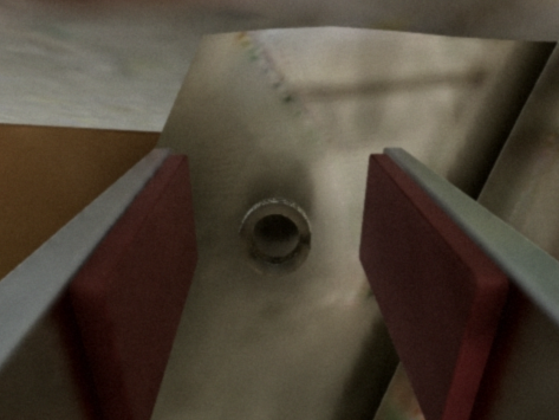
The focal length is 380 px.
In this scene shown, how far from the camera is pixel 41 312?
0.099 ft

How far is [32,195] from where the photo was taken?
0.104m

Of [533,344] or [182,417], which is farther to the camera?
[182,417]

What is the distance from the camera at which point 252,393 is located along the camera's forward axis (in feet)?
0.345

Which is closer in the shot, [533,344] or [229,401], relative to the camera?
[533,344]

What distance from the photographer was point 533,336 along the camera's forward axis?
0.032 metres

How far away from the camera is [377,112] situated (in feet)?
0.346

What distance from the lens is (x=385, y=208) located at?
2.46 inches

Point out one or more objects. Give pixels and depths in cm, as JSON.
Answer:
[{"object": "metal ring", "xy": [245, 239], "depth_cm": 9.3}]

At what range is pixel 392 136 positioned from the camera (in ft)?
0.347

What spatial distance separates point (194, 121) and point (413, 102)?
0.060 m

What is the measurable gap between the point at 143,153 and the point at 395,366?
0.299ft

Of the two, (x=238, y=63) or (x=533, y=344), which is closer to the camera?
(x=533, y=344)

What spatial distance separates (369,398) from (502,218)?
6.0cm

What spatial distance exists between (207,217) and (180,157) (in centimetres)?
3.8

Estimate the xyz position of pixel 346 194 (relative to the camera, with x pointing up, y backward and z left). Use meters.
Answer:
(0.004, -0.106, -0.019)

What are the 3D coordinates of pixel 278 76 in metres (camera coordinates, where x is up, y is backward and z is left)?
(0.036, -0.105, 0.000)

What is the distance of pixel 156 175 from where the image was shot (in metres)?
0.060
